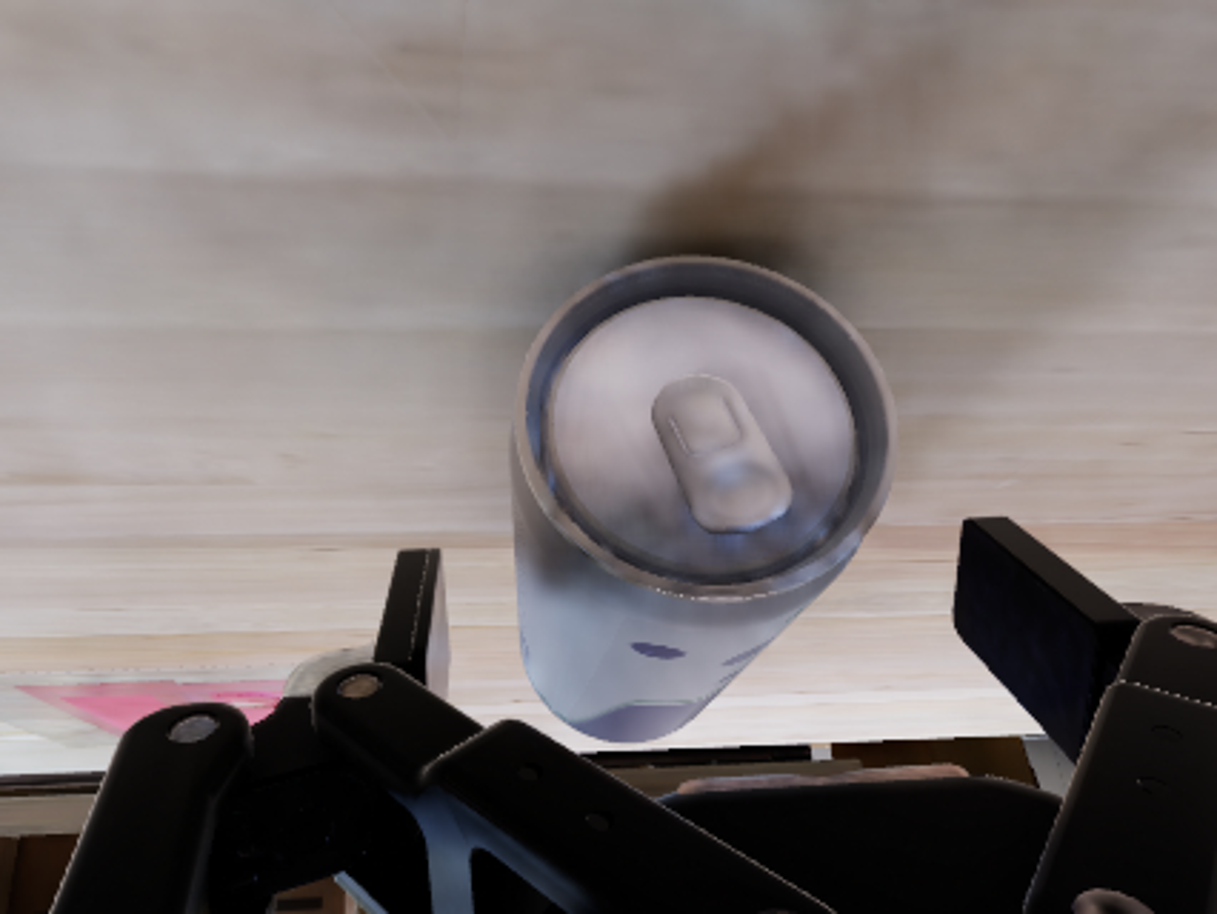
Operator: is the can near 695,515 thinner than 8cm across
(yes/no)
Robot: Yes
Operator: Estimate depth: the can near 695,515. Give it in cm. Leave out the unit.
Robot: 12.1
